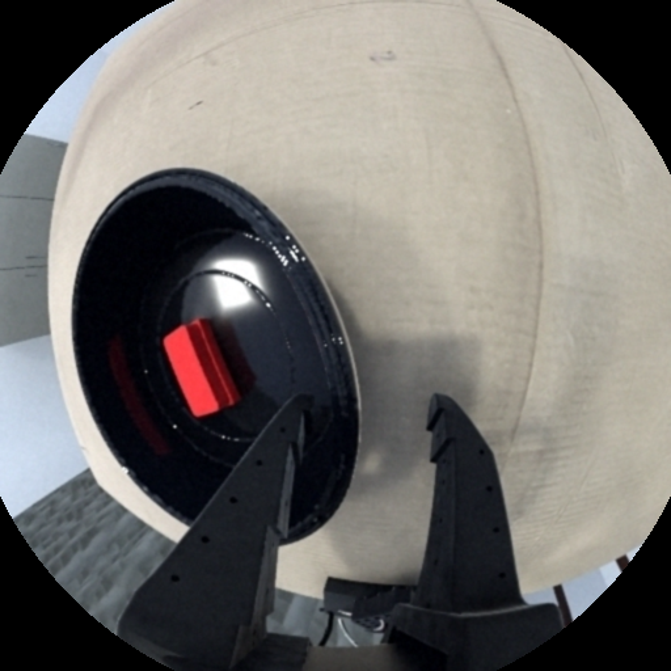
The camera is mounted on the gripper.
Is the gripper currently to the right of the red block at (199,380), so that it must move left? True or false?
=> True
Is the gripper currently to the right of the surface at (228,308), so that it must move left? True or false?
=> True
Is the gripper currently to the right of the surface at (106,288), so that it must move left? True or false?
=> True
Work out how far the gripper fingertips are from the surface at (357,319).
=> 3.0 centimetres
What forward distance along the approach axis separates the fingertips from the red block at (199,380)?
=> 1.2 centimetres
how far in front of the tool tip is the surface at (106,288), along the approach
=> 3.3 centimetres
